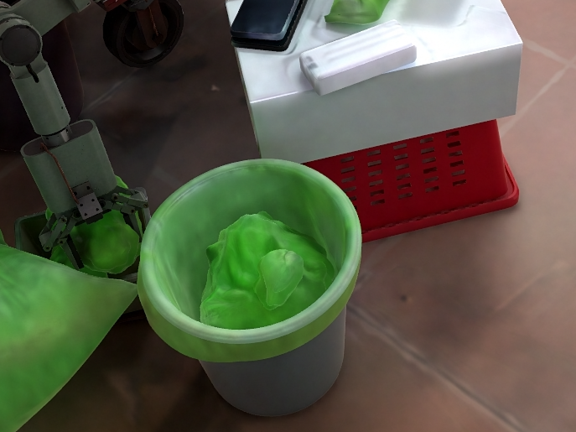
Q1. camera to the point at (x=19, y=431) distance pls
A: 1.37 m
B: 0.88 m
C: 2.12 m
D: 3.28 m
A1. A

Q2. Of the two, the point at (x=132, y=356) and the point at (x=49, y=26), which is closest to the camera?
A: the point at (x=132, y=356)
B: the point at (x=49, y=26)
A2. B

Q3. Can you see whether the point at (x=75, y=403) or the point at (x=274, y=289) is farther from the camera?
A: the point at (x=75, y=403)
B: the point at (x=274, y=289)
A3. A

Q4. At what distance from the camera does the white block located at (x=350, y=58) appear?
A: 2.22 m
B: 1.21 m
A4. B

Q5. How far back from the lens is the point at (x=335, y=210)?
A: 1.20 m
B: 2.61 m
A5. A

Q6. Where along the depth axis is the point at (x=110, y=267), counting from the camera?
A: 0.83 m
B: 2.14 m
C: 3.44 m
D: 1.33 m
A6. D

